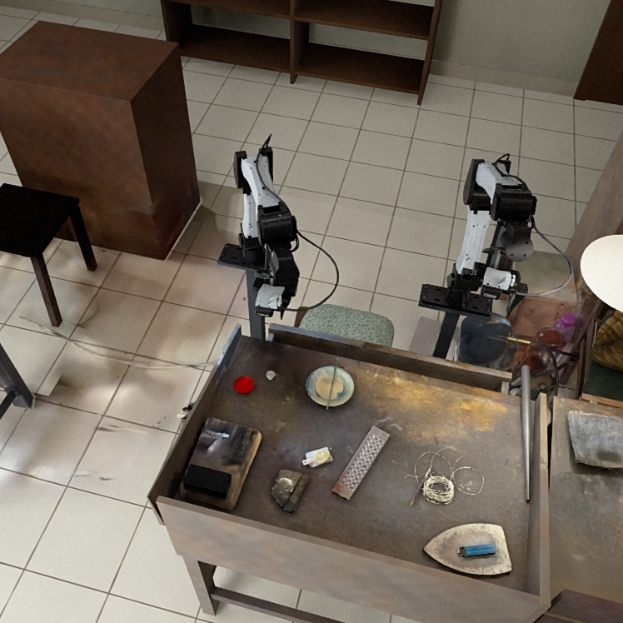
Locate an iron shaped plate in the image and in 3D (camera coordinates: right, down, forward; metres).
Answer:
(476, 535), at (0.371, 0.503, 1.454)

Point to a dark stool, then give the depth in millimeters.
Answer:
(25, 211), 2651 millimeters

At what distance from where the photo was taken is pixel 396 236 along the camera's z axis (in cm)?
322.7

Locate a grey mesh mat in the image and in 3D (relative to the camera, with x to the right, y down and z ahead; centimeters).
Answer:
(597, 450), at (68.5, 33.2, 155.5)

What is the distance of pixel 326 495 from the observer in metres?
1.51

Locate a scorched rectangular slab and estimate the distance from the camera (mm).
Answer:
(221, 462), 1521 mm

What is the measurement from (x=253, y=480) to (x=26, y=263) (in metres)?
2.03

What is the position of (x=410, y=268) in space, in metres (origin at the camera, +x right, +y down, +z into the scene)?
(0.470, -0.204, 3.093)

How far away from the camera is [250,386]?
66.70 inches

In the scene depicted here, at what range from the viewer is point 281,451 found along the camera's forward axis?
158.2 cm

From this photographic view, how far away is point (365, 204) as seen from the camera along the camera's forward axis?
11.070 ft

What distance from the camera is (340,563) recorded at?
137.3 centimetres

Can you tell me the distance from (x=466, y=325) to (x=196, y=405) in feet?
4.81

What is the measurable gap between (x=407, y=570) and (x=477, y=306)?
0.83 m

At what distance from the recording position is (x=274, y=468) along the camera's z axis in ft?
5.10

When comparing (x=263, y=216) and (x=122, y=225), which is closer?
(x=263, y=216)

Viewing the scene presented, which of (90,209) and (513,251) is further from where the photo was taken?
(90,209)

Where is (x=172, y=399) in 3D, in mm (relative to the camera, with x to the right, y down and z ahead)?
(-556, 353, 2600)

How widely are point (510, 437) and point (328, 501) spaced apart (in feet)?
1.61

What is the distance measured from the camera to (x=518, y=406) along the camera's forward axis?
1.68m

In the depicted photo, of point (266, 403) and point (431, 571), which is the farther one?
point (266, 403)
